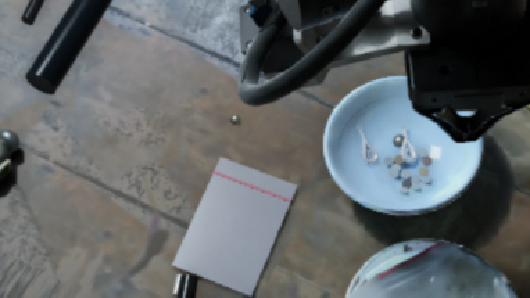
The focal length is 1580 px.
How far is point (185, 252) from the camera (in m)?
0.909
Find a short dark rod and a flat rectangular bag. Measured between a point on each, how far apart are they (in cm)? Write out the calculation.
Short dark rod: pixel (25, 17), depth ≈ 99.6 cm
Flat rectangular bag: pixel (232, 222), depth ≈ 91.7 cm
Gap across the image ≈ 17.9 cm
Depth gap = 99.6 - 91.7 = 7.9 cm
Straight-line distance = √(gap across the image² + depth gap²) = √(17.9² + 7.9²) = 19.6 cm
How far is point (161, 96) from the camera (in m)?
0.968
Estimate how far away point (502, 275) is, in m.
0.853
